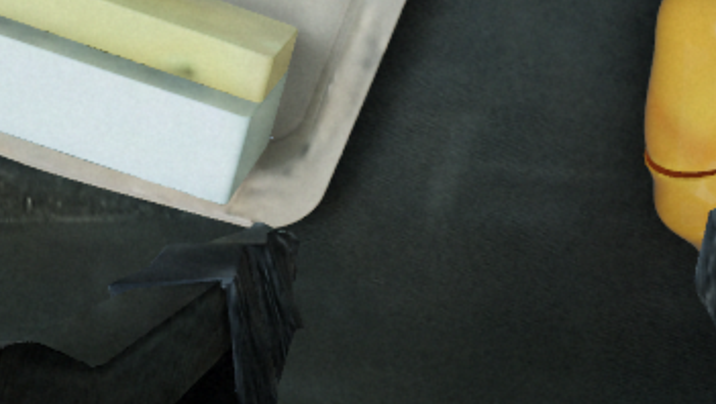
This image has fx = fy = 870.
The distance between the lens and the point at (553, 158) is 8 in.
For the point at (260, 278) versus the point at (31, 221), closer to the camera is the point at (260, 278).
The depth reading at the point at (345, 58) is 8 in.
